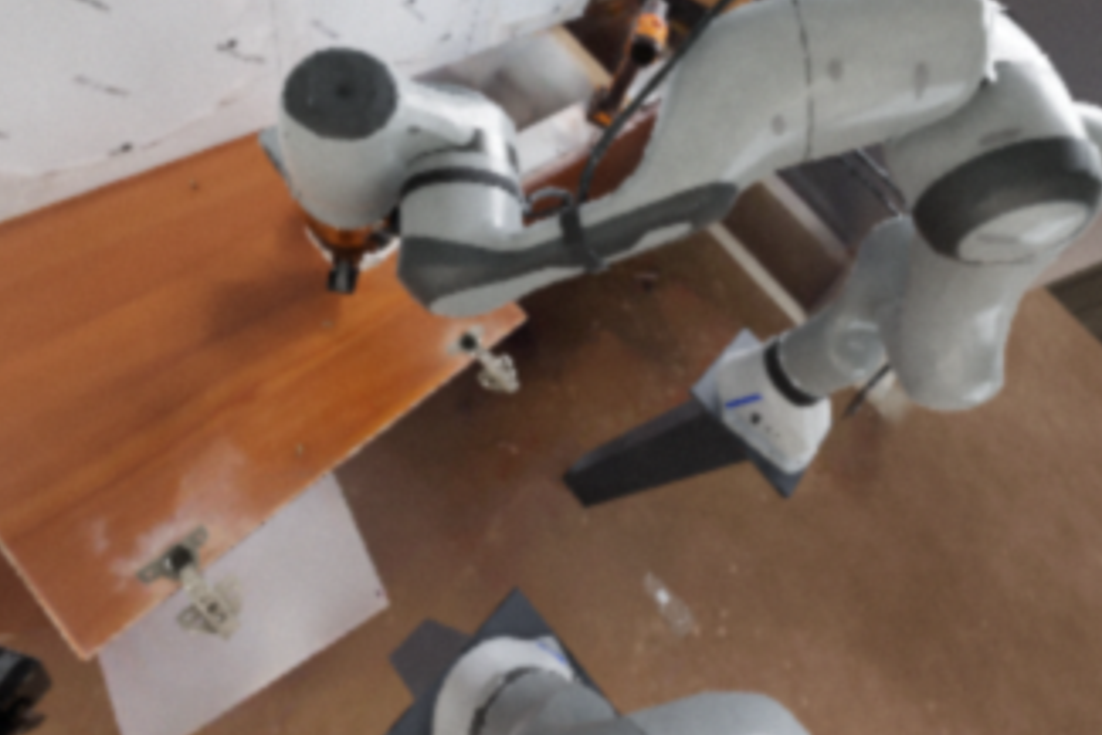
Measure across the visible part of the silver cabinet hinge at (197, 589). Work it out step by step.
Physical span ≈ 11.1 cm
Opposite edges: (168, 549), (230, 633)
Apparent span = √((230 - 168)² + (633 - 549)²) = 104 px
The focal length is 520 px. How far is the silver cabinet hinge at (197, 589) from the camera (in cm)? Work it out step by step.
Depth = focal length × physical span / apparent span = 520 × 11.1 / 104 = 55.5 cm
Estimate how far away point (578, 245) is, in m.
0.351
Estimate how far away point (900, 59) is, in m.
0.297
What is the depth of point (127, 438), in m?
0.559
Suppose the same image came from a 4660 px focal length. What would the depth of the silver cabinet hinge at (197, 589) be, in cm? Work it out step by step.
Depth = focal length × physical span / apparent span = 4660 × 11.1 / 104 = 497.4 cm
